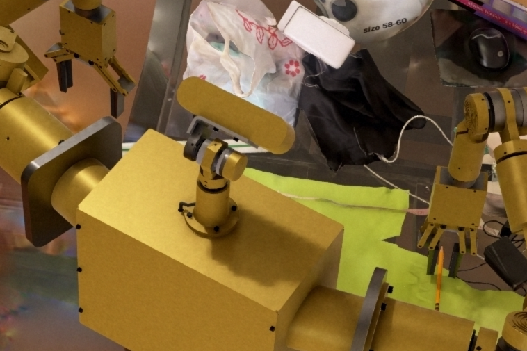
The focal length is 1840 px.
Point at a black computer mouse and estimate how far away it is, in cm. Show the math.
Pixel: (479, 43)
Opposite edges: (473, 56), (506, 40)
Apparent size = sqrt((506 - 473)^2 + (56 - 40)^2) = 37 px
Actual size ≈ 6.9 cm
Distance from the camera = focal length * actual size / apparent size = 1840 * 6.9 / 37 = 343.1 cm
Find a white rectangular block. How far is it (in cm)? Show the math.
Pixel: (325, 34)
Opposite edges: (283, 14), (347, 56)
Apparent size = sqrt((347 - 283)^2 + (56 - 14)^2) = 77 px
Actual size ≈ 13.8 cm
Distance from the camera = focal length * actual size / apparent size = 1840 * 13.8 / 77 = 329.8 cm
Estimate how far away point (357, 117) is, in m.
3.250
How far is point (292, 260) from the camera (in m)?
2.357
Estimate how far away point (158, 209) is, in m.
2.393
